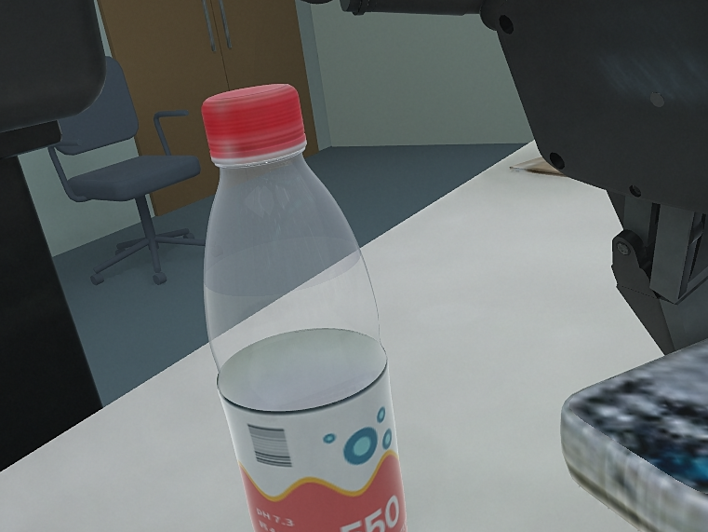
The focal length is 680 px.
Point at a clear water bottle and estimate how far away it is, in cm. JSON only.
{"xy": [270, 276], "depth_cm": 21.9}
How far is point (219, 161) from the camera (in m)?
0.219
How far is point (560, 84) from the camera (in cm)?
14.2
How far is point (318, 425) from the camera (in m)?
0.236
